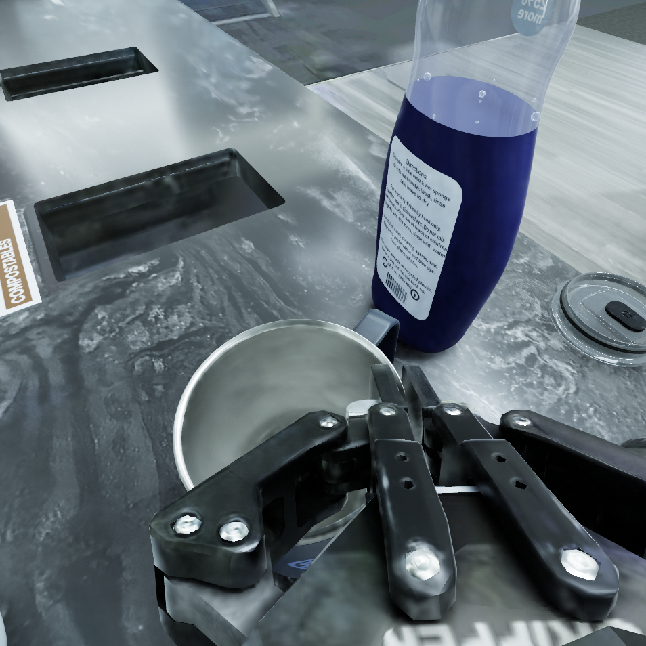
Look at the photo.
For this image, determine the depth of the blue dish soap bottle at (x=460, y=230). (in centimeters)

The camera is 22.5 cm from the blue dish soap bottle at (x=460, y=230).

I wonder if the surface at (x=15, y=202) is further away from the camera than the clear lid at (x=610, y=321). (yes/no)

yes

How far is the surface at (x=185, y=363) from me, looking through this camera? (in centimeters)

Its depth is about 31.7 cm.

Figure out whether the surface at (x=489, y=362) or the surface at (x=496, y=222) is nearer the camera.

The surface at (x=496, y=222).

camera to the surface at (x=97, y=223) distance pls
(in centimeters)

61.3 cm, roughly.

how far away is the surface at (x=563, y=547) from the camera in this shot
(in centimeters)

7.1 cm or so.

